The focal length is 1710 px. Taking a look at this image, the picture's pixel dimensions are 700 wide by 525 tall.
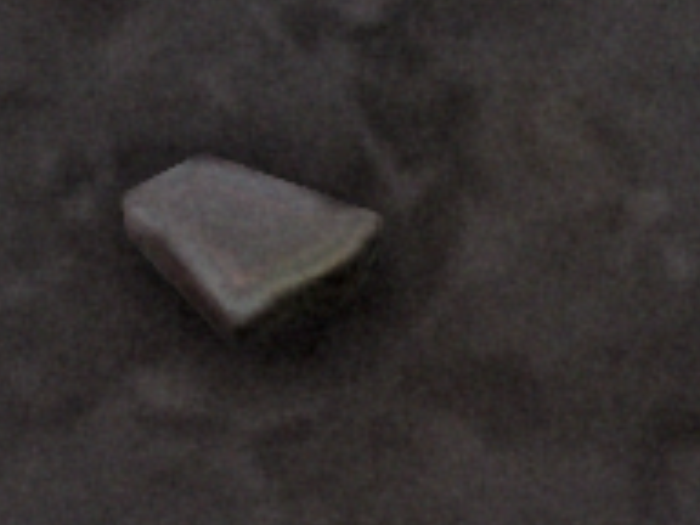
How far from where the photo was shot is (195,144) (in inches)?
8.97

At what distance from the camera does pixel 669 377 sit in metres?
0.208

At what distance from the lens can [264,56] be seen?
0.237 m

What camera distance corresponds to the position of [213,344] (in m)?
0.210

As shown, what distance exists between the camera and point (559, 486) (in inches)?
7.84

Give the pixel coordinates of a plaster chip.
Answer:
[311, 271]

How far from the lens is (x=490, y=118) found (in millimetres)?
232

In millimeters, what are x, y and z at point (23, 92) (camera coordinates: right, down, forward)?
(-44, -23, 232)

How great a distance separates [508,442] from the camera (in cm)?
20.3

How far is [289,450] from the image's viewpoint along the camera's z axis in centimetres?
20.1
